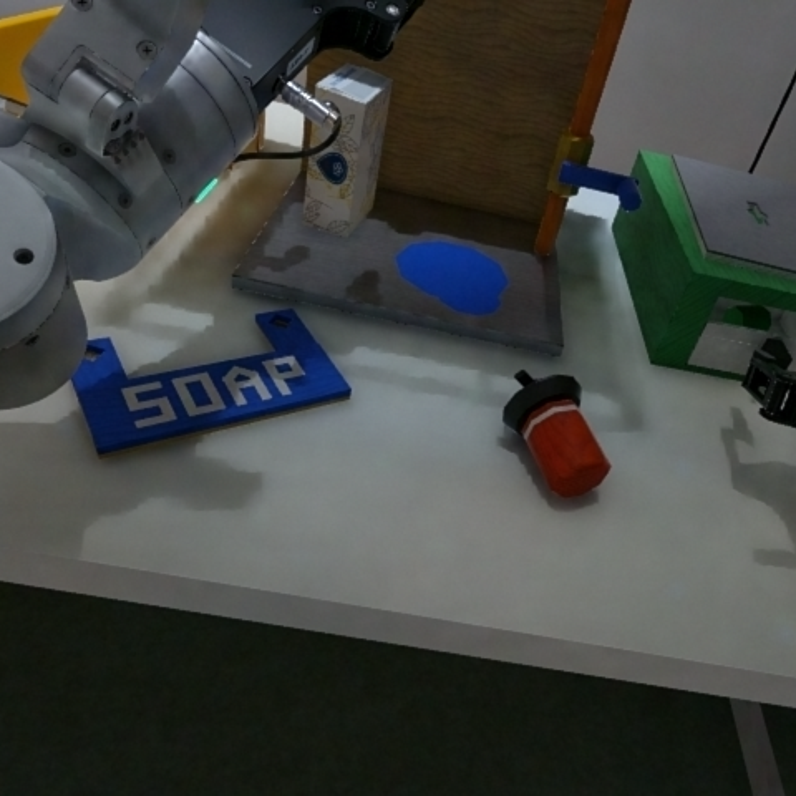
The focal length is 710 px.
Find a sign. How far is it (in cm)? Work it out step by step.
Pixel: (229, 385)
Opposite edges: (79, 403), (319, 346)
Size in pixels = √((319 − 79)² + (403 − 346)²) = 247 px
Actual size ≈ 12.7 cm
Depth = focal length × actual size / size in pixels = 710 × 12.7 / 247 = 36.5 cm
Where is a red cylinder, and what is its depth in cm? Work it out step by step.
Pixel: (572, 446)
Opposite edges: (519, 371), (598, 485)
Size in pixels = √((598 − 519)² + (485 − 371)²) = 139 px
Actual size ≈ 7.3 cm
Depth = focal length × actual size / size in pixels = 710 × 7.3 / 139 = 37.3 cm
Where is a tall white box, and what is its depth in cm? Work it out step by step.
Pixel: (332, 203)
Opposite edges: (331, 233), (356, 66)
Size in pixels = √((356 − 331)² + (233 − 66)²) = 169 px
Actual size ≈ 11.4 cm
Depth = focal length × actual size / size in pixels = 710 × 11.4 / 169 = 47.9 cm
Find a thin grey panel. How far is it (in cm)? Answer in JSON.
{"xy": [735, 236], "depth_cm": 48.3}
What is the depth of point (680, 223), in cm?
49.8
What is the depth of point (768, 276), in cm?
46.1
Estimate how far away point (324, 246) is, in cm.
49.5
